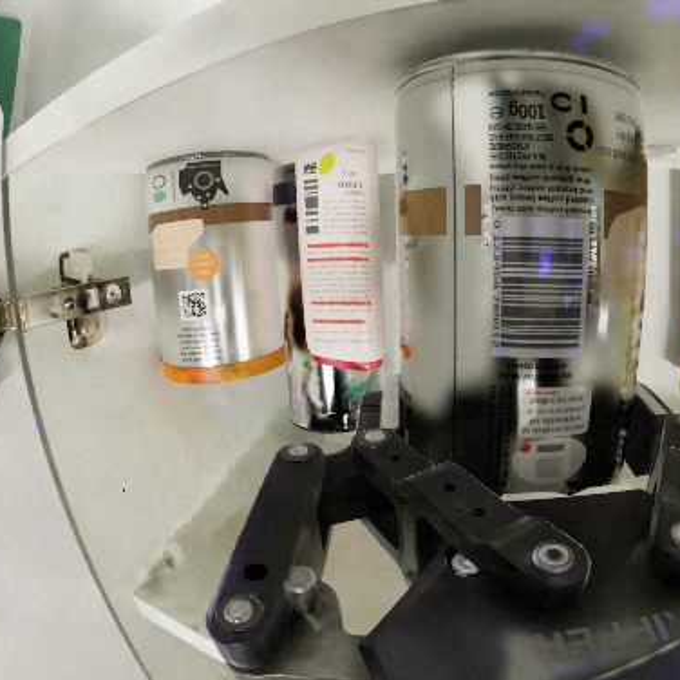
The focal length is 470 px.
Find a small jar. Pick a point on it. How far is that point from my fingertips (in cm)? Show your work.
Where the fingertips would meet: pixel (500, 385), depth ≈ 16.5 cm
Small jar: pixel (344, 283), depth ≈ 23.0 cm
Forward = object depth - fingertip depth = 23.0 - 16.5 = 6.5 cm
Right of the fingertips ≈ -6.5 cm
Down from the fingertips ≈ -4.6 cm
Total distance = √(forward² + right² + down²) = √(6.5² + (-6.5)² + (-4.6)²) = 10.3 cm
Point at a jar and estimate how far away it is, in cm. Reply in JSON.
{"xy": [230, 246], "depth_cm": 21.3}
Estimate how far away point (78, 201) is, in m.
0.19
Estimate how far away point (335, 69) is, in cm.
11.1
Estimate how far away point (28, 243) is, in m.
0.17
